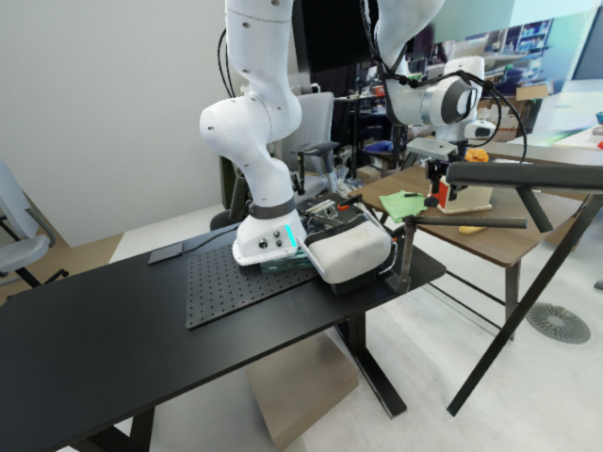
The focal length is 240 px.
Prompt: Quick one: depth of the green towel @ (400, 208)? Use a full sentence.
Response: The camera depth at the green towel @ (400, 208) is 85 centimeters.

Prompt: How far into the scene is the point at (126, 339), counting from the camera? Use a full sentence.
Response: The point at (126, 339) lies at roughly 56 centimeters from the camera.

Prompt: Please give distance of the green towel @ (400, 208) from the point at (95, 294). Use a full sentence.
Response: As the crow flies, the green towel @ (400, 208) to the point at (95, 294) is 103 centimeters.

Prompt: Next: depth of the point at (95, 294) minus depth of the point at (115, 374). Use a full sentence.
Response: Compared with the point at (115, 374), the point at (95, 294) is farther from the lens by 23 centimeters.

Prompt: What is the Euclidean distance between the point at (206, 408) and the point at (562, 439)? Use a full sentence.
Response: The distance from the point at (206, 408) to the point at (562, 439) is 136 centimeters.

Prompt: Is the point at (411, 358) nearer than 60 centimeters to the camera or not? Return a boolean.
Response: False

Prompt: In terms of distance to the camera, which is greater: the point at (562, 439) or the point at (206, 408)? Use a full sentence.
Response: Of the point at (562, 439) and the point at (206, 408), the one sitting further away is the point at (206, 408).

